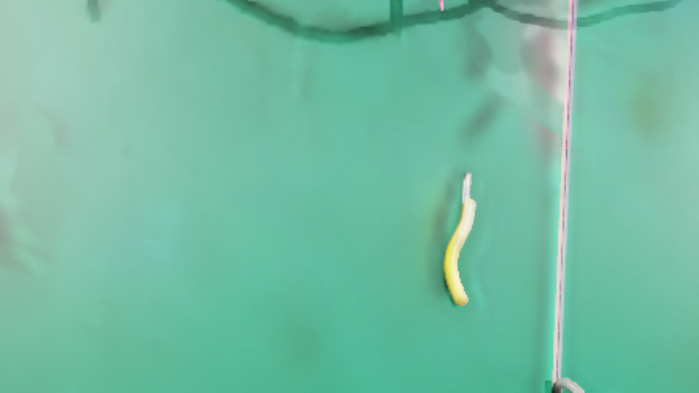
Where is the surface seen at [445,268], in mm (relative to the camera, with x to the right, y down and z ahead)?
(43, 35, 372)

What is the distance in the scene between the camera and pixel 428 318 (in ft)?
1.21

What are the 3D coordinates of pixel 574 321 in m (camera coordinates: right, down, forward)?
(0.116, 0.068, 0.424)

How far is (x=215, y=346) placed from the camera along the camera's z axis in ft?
1.01

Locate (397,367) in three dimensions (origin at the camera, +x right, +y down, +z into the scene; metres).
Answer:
(0.020, 0.081, 0.359)

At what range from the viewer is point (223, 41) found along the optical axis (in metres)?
0.31

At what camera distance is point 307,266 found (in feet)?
1.09

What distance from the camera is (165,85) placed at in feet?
0.97

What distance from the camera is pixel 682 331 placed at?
0.47m

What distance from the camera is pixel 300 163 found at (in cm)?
33.1

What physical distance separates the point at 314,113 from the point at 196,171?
0.06 metres

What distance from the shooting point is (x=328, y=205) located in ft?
1.11

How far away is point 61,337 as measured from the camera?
27.1 cm
